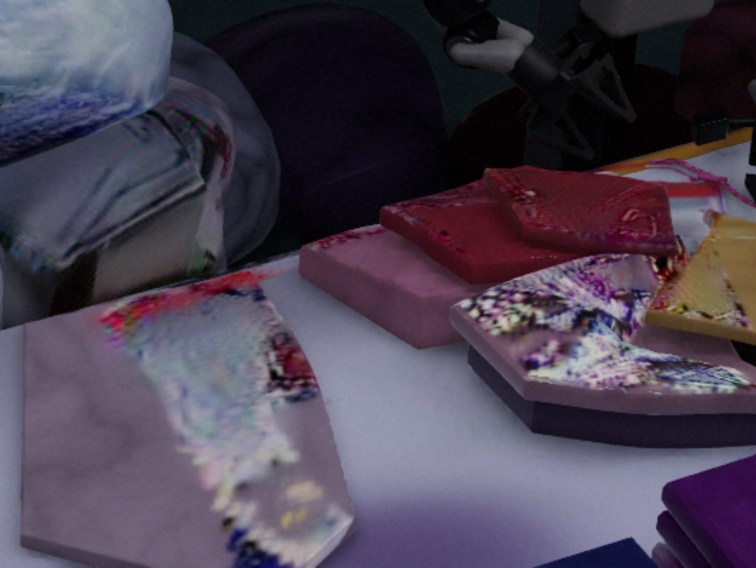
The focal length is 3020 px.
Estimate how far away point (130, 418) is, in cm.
337.6
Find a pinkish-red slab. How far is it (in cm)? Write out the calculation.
Pixel: (594, 206)
Edges: (499, 205), (671, 217)
Apparent size = sqrt((671 - 499)**2 + (217 - 205)**2) = 172 px
Physical size ~ 20.7 cm
Distance from the camera = focal length * physical size / apparent size = 3020 * 20.7 / 172 = 363.5 cm
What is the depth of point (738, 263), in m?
3.545
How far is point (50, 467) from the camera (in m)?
3.298
